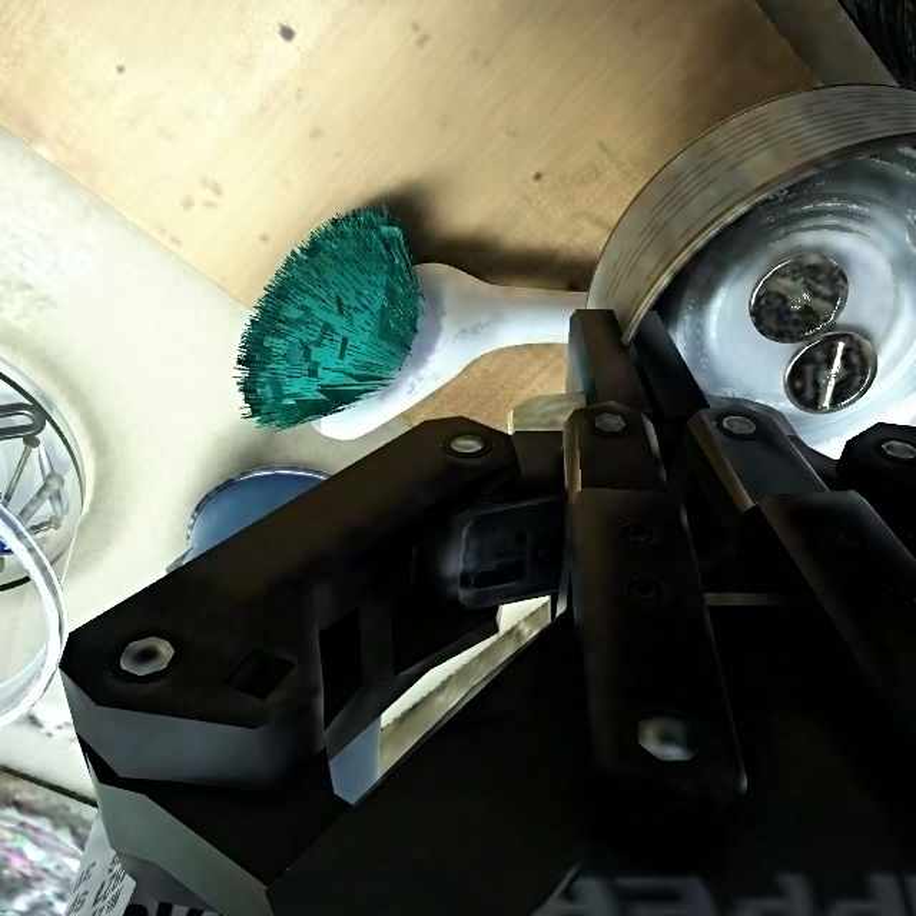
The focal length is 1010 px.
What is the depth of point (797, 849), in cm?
7.6
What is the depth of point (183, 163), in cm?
24.1
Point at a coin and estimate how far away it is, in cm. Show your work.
Position in the image: (790, 288)
Opposite edges: (751, 321), (845, 274)
Size in the image = √((845 - 751)² + (321 - 274)²) = 105 px
Real size ≈ 1.8 cm
Distance = focal length × real size / size in the image = 1010 × 1.8 / 105 = 17.3 cm
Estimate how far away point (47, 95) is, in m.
0.231
